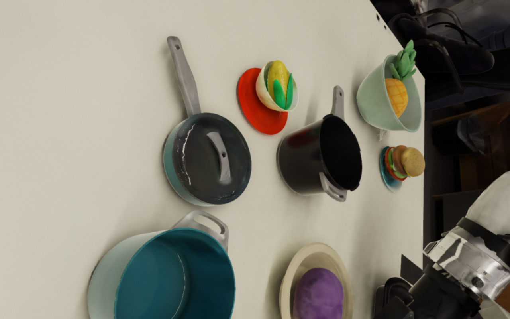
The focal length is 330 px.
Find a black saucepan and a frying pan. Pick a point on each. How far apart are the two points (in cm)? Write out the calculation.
Black saucepan: at (314, 168), depth ≈ 45.4 cm
Frying pan: at (184, 67), depth ≈ 39.2 cm
Gap in the image plane ≈ 20.8 cm
Depth gap = 45.4 - 39.2 = 6.2 cm
Straight-line distance = sqrt(gap in the image plane^2 + depth gap^2) = sqrt(20.8^2 + 6.2^2) = 21.7 cm
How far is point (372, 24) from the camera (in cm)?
86.5
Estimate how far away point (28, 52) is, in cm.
30.8
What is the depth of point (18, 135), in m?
0.29
